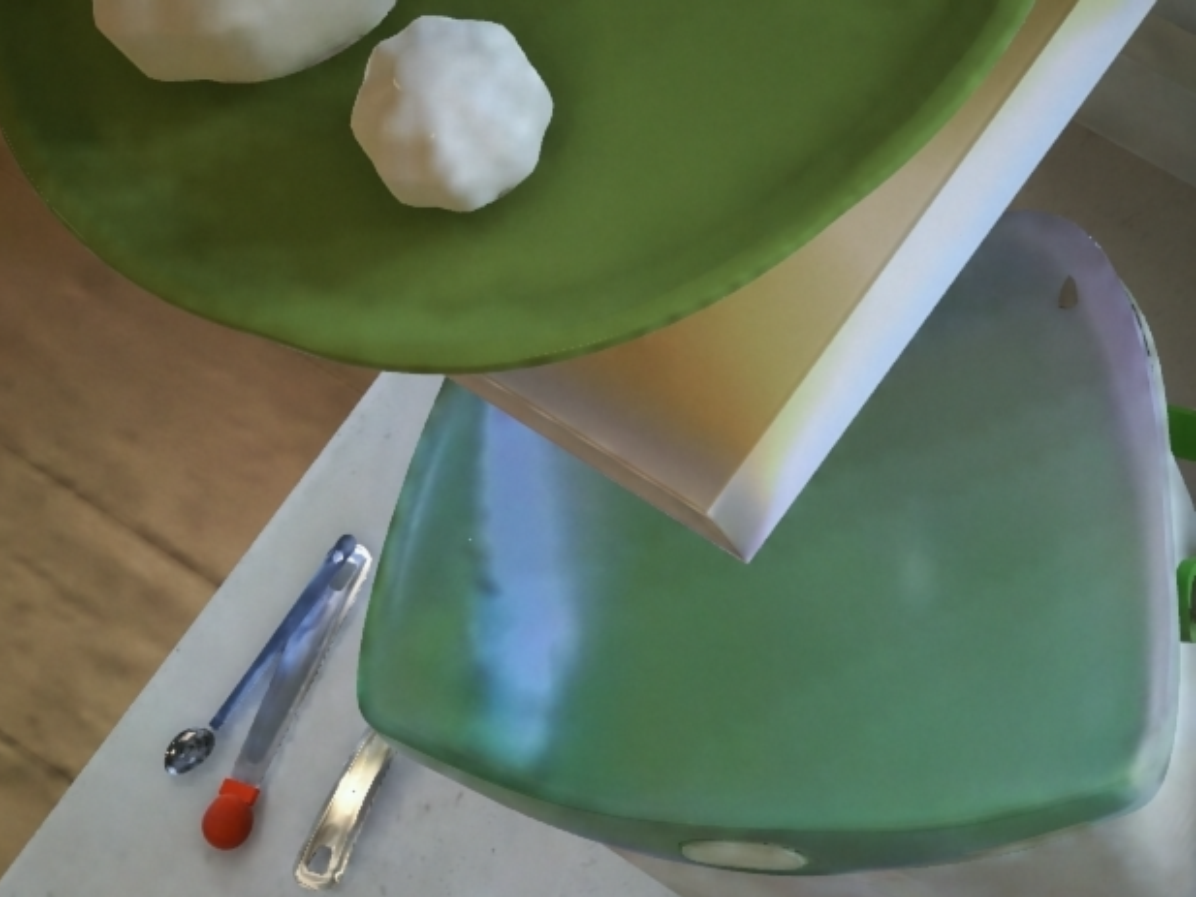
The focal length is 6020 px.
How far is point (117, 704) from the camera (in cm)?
334.7
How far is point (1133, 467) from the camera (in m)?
1.908
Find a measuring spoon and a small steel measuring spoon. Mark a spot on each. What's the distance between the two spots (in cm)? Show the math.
Measuring spoon: at (367, 756), depth ~ 221.1 cm
Small steel measuring spoon: at (295, 617), depth ~ 225.1 cm
Offset across the image ~ 5.8 cm
Depth offset = 225.1 - 221.1 = 4.0 cm
Straight-line distance = sqrt(offset across the image**2 + depth offset**2) = sqrt(5.8**2 + 4.0**2) = 7.0 cm
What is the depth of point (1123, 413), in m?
1.915
